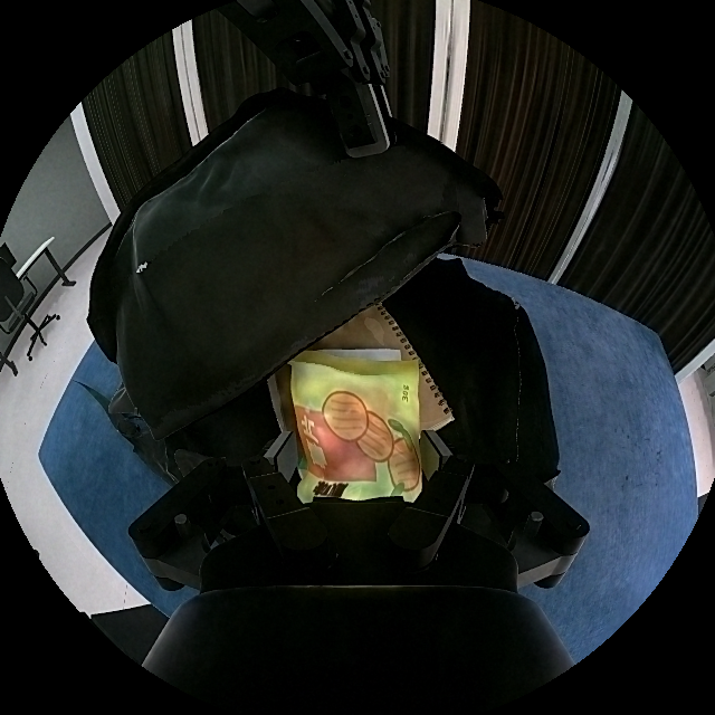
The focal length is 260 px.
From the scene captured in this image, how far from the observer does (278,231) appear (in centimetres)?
11.1

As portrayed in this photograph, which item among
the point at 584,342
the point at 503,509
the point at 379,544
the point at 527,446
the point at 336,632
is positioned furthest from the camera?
the point at 584,342

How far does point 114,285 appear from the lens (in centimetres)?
10.7

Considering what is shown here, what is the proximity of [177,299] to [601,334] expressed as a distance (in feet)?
1.780

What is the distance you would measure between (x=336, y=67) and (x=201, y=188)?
10.3 centimetres

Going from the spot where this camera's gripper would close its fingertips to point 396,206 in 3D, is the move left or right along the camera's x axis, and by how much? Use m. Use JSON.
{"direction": "right", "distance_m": 0.021}

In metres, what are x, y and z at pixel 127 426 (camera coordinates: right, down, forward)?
(-0.266, 0.080, 0.211)

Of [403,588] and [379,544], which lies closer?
[403,588]

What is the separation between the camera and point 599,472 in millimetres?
189

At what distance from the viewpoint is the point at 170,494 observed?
0.216 ft

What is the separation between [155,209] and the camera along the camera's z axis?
101 mm

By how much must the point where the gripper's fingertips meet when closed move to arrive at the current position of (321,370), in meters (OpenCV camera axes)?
(-0.022, -0.044, 0.004)

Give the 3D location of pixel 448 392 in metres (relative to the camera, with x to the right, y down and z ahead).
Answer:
(0.086, 0.033, 0.234)

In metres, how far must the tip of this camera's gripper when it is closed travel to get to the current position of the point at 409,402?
0.040

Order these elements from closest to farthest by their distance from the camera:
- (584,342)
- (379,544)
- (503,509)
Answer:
(379,544), (503,509), (584,342)

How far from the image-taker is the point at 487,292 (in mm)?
217

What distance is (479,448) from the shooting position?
0.660ft

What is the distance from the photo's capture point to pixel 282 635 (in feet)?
0.047

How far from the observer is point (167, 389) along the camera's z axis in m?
0.111

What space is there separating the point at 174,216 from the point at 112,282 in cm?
6.4

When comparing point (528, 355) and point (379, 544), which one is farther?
point (528, 355)

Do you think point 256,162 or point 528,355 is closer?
point 256,162

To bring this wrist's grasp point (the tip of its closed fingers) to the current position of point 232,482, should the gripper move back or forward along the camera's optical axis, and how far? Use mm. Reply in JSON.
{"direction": "back", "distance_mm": 55}

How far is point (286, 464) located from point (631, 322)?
666 millimetres

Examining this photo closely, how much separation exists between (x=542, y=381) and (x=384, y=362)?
14.4 cm

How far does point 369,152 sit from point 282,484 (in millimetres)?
148

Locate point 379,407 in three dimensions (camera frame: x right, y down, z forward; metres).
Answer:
(0.012, 0.027, 0.137)
